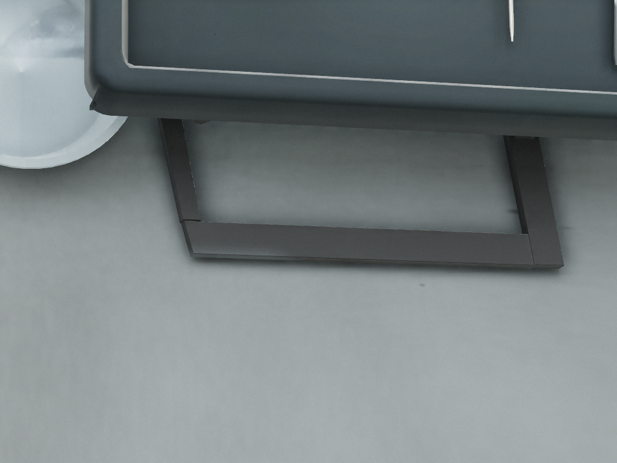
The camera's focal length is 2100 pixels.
What distance separates the point at 284,76 from the camera? Report lengths in centimetres.
=> 97.3
From the point at 216,103, how far is the point at 355,31? Report lengths in centimetres.
=> 8.8
How far off is the point at 28,26 from whoever took this picture? Report lengths in centimetres.
=> 103.7
Length of the straight line joining the point at 288,31 and the point at 284,76? Report lengths in centimetres.
=> 4.3
i need the depth for the point at 216,103
Report lengths in centimetres.
=> 97.2
Depth of the point at 288,31 from the viewer? Report lengths in centimetres.
=> 100.8
how far apart the point at 299,53 and the point at 28,26
Report lengths in centimetres.
=> 13.8
Estimate depth: the point at 355,31. Report lengths in centimetres.
=> 101.7
